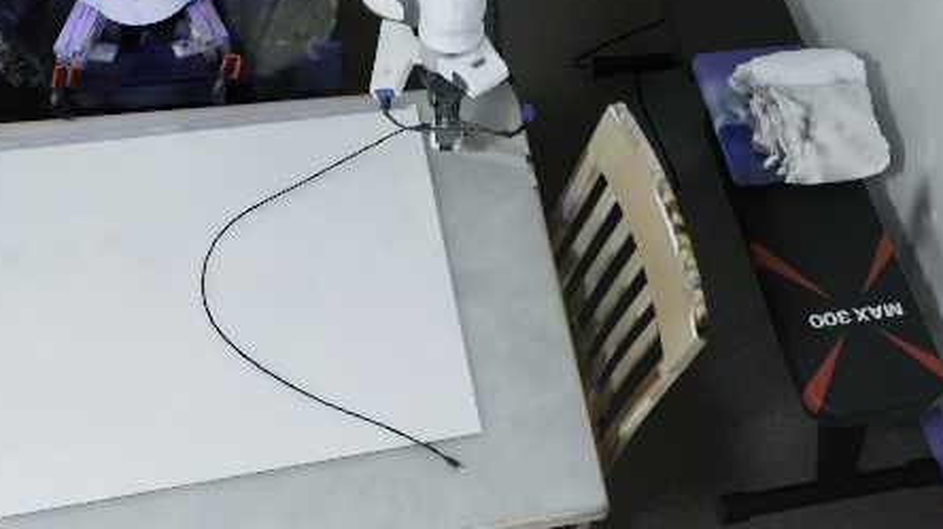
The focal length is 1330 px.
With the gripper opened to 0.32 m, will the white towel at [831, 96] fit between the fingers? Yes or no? yes
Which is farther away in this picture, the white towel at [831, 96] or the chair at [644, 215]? The more distant is the white towel.
